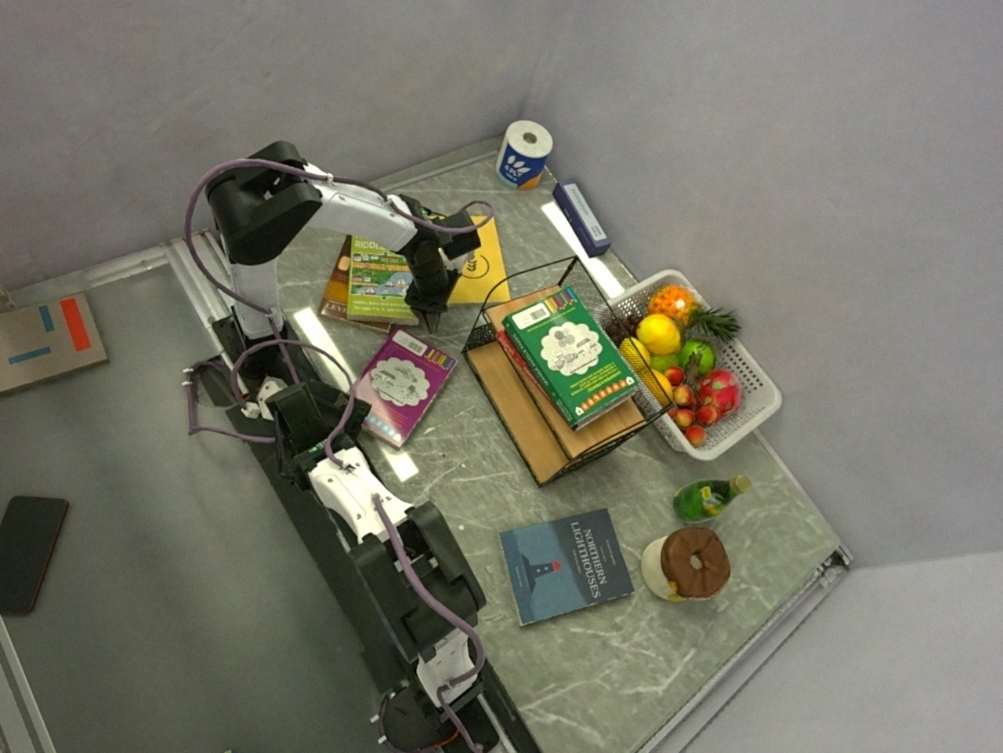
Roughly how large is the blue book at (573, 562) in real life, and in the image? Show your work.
Actual size ≈ 21.1 cm
Endpoints: (506, 580), (621, 551)
Size in pixels = √((621 - 506)² + (580 - 551)²) = 119 px
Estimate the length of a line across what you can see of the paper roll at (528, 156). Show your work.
Actual size ≈ 10.2 cm
Endpoints: (501, 147), (546, 162)
Size in pixels = √((546 - 501)² + (162 - 147)²) = 47 px
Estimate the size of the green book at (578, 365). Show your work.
Actual size ≈ 19.6 cm
Endpoints: (536, 302), (605, 405)
Size in pixels = √((605 - 536)² + (405 - 302)²) = 124 px
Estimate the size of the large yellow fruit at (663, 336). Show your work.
Actual size ≈ 9.1 cm
Endpoints: (646, 317), (677, 352)
Size in pixels = √((677 - 646)² + (352 - 317)²) = 47 px
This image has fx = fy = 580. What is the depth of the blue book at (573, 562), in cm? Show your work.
Depth = focal length × actual size / size in pixels = 580 × 21.1 / 119 = 102.8 cm
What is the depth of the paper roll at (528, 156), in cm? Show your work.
Depth = focal length × actual size / size in pixels = 580 × 10.2 / 47 = 125.9 cm
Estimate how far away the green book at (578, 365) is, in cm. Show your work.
Depth = focal length × actual size / size in pixels = 580 × 19.6 / 124 = 91.7 cm
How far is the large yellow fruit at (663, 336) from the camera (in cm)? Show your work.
Depth = focal length × actual size / size in pixels = 580 × 9.1 / 47 = 112.3 cm
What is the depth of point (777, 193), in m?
0.949
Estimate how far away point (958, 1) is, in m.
0.666
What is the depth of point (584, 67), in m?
1.167
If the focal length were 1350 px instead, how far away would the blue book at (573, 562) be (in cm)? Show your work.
Depth = focal length × actual size / size in pixels = 1350 × 21.1 / 119 = 239.4 cm
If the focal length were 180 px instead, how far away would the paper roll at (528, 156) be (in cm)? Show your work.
Depth = focal length × actual size / size in pixels = 180 × 10.2 / 47 = 39.1 cm
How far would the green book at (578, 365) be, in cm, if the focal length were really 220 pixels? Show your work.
Depth = focal length × actual size / size in pixels = 220 × 19.6 / 124 = 34.8 cm
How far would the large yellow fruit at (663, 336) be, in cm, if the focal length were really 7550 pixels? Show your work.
Depth = focal length × actual size / size in pixels = 7550 × 9.1 / 47 = 1461.8 cm
